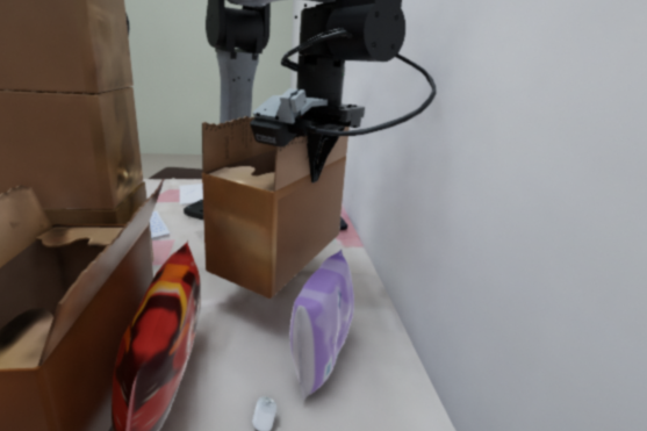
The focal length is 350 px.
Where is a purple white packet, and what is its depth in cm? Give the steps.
Pixel: (325, 317)
Endpoints: (300, 385), (341, 251)
Apparent size = √((341 − 300)² + (385 − 251)²) = 140 px
Physical size ≈ 15.0 cm
Depth = focal length × physical size ÷ apparent size = 350 × 15.0 ÷ 140 = 37.5 cm
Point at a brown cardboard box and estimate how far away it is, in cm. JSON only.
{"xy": [273, 231], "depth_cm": 39.6}
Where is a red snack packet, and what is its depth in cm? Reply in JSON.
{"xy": [136, 400], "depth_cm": 25.7}
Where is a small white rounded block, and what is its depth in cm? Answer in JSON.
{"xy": [265, 411], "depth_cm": 32.9}
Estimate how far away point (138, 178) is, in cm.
52.0
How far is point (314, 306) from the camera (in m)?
0.341
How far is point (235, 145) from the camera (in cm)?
47.1
